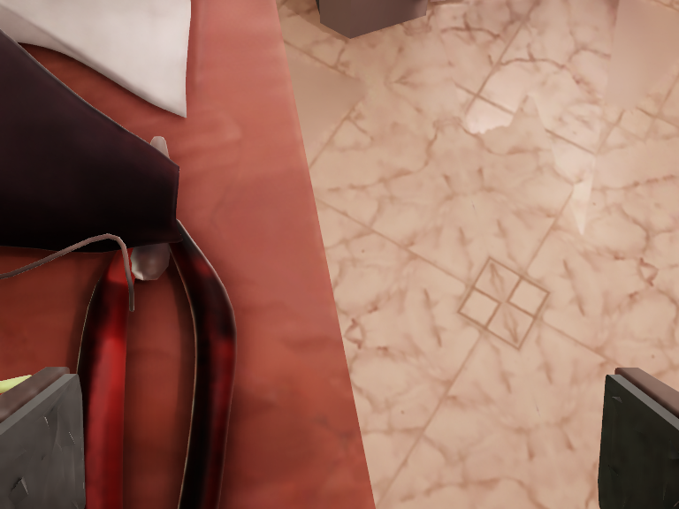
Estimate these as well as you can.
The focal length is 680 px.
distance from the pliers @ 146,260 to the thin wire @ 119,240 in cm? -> 2.4
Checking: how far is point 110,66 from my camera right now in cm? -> 24.4
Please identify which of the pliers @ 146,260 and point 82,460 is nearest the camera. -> point 82,460
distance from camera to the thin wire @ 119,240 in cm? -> 18.7
